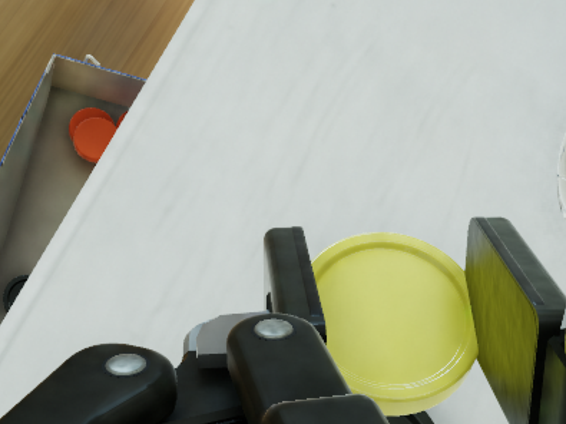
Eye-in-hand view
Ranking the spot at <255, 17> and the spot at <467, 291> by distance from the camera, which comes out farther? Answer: The spot at <255, 17>
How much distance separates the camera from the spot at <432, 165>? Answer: 27.1 centimetres
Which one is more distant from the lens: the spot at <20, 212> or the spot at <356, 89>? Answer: The spot at <20, 212>
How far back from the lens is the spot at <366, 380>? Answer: 16.4 centimetres
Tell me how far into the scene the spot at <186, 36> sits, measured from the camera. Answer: 26.5 centimetres
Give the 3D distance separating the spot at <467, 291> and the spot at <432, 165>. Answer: 10.1 centimetres
